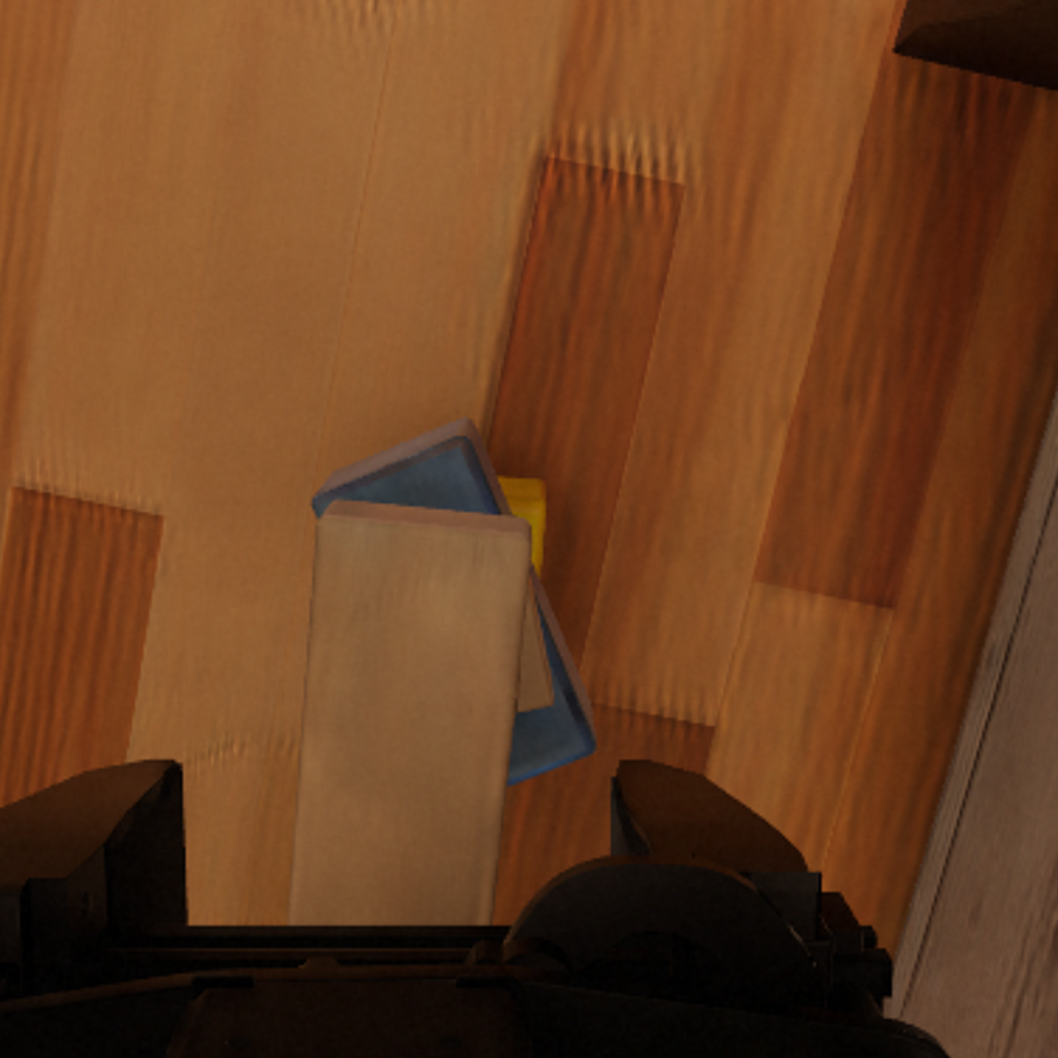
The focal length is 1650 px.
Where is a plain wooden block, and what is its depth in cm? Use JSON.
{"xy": [392, 848], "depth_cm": 22.9}
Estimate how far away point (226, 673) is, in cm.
34.7
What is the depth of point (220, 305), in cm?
32.8
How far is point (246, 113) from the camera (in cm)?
31.9
